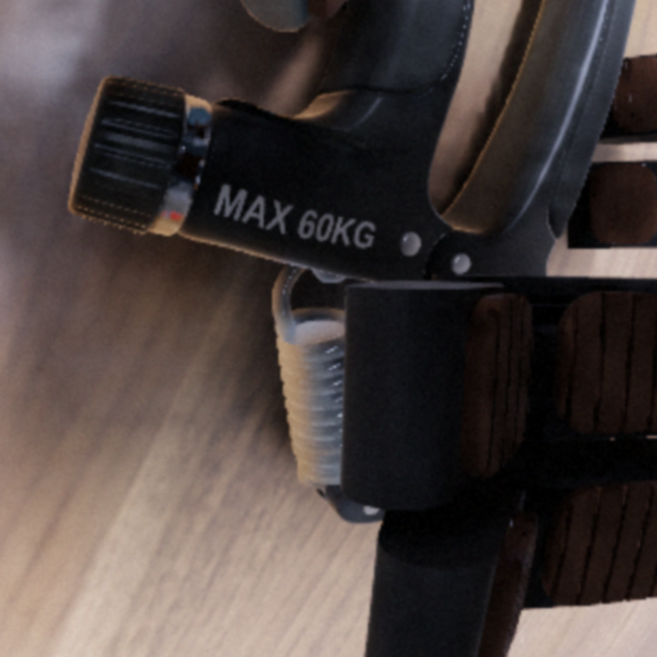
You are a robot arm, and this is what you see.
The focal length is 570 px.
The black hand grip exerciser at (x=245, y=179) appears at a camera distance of 3.0 in.
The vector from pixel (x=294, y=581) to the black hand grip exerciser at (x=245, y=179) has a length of 4.0 in.
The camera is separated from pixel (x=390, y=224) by 3.5 in.
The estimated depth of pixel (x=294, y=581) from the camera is 5.3 in.
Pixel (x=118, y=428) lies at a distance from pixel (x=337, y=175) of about 2.5 in.
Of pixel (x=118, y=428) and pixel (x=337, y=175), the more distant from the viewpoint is pixel (x=118, y=428).
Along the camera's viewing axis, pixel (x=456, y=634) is 1.8 in out.
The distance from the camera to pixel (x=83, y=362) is 3.9 in.
